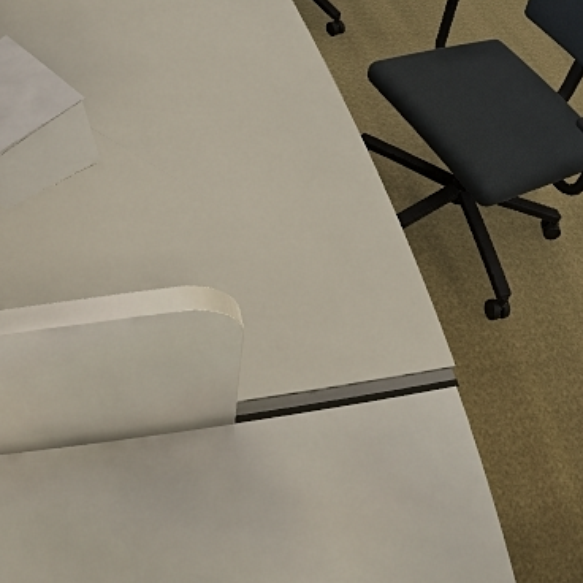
Q: Find the distance between pixel [417, 320] and the camera. In mm, please.
A: 683 mm
Q: How much distance separates the camera from pixel [297, 189] in mm?
A: 767 mm
Q: How much is the distance from pixel [83, 35] to pixel [379, 406] in mm?
A: 729 mm
Q: Say the depth of pixel [379, 406]. In mm, please.
A: 621 mm
Q: the depth at pixel [83, 35] in mm?
A: 912 mm
Q: Checking: how far is pixel [35, 240] from my camera right now in mm?
A: 683 mm
Q: How far does the camera sit from pixel [349, 574] in mm?
A: 526 mm
Q: What is the distance between the camera and pixel [290, 7] in mm?
A: 1004 mm
